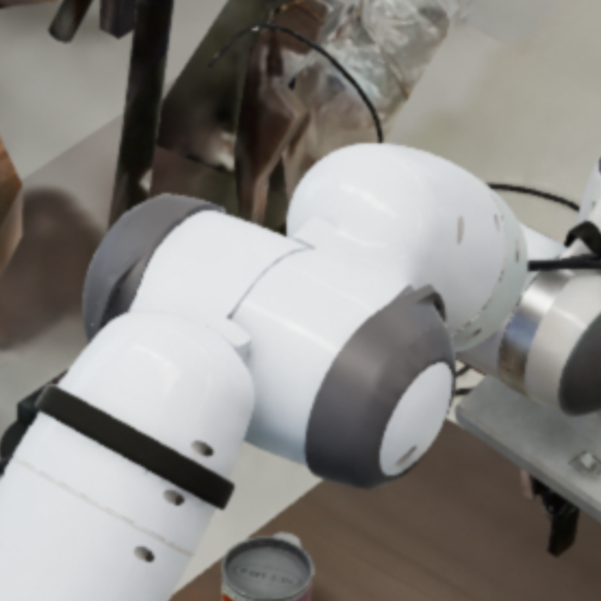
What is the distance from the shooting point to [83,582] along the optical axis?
83.76 inches

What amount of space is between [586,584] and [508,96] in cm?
166.1

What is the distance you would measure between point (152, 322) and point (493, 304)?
27.6 cm

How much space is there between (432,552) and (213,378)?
0.897 metres

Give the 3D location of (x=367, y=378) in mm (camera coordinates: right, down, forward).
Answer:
(36, 42, 2184)

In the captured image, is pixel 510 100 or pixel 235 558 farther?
pixel 510 100

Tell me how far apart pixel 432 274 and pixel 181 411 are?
0.705ft

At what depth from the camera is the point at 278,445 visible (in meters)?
2.224

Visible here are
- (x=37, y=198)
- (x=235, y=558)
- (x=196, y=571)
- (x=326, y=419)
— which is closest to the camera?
(x=326, y=419)

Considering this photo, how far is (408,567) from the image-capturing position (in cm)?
300.8

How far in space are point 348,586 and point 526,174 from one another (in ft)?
5.130

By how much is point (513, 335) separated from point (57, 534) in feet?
1.727

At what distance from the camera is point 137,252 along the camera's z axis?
2242 millimetres

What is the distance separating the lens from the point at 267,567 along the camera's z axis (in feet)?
9.619

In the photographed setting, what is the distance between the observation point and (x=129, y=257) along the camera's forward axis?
224.2 centimetres

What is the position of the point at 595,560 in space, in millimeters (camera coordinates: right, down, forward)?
(217, 191, 3022)

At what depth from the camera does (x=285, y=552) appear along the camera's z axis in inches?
115.95

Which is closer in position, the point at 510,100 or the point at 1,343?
the point at 1,343

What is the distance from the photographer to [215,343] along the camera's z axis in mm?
2164

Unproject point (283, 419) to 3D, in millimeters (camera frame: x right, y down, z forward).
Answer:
(-9, 64, 2207)

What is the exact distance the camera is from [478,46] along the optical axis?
4.673m

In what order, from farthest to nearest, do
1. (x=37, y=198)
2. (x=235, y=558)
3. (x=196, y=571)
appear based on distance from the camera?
(x=37, y=198)
(x=196, y=571)
(x=235, y=558)
